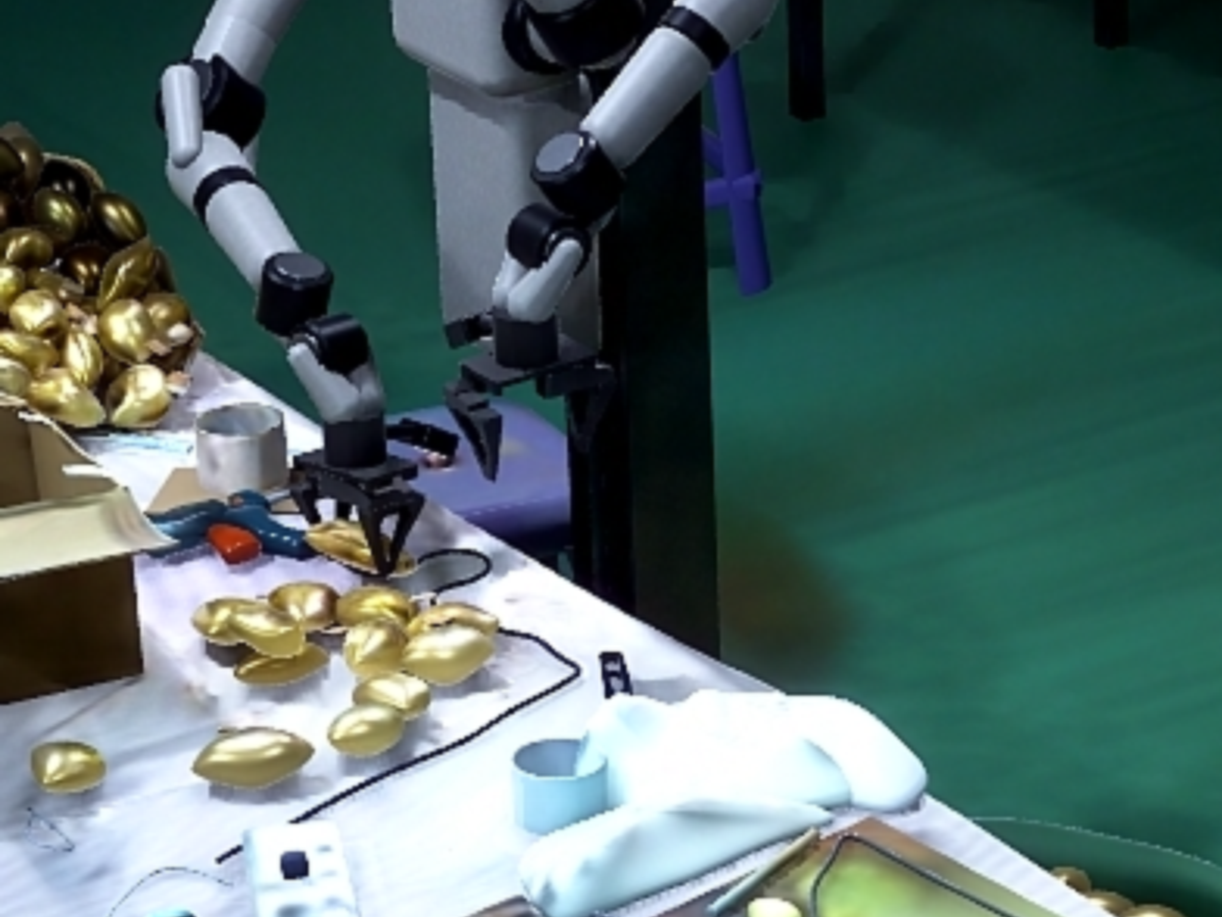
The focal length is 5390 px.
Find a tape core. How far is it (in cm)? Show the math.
Position in the image: (556, 806)
Opposite edges: (511, 786), (607, 786)
Apparent span = 607 - 511 = 96 px
Real span ≈ 7.9 cm
Depth = focal length * real span / apparent span = 5390 * 7.9 / 96 = 443.6 cm
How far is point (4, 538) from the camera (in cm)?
454.5
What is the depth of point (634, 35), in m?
4.87
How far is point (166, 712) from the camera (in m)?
4.64
